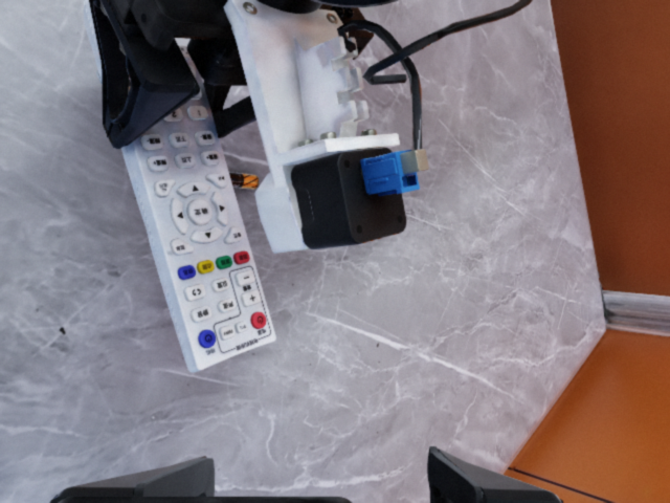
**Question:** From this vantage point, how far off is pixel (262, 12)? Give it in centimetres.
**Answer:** 20.0 centimetres

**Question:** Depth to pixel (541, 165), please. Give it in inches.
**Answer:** 28.0 inches

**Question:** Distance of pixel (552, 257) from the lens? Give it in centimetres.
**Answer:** 73.5 centimetres

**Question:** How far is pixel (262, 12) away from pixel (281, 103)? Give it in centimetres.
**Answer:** 3.1 centimetres

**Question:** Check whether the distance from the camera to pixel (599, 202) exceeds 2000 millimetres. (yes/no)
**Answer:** no

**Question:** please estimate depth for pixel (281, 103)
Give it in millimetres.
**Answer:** 203 millimetres

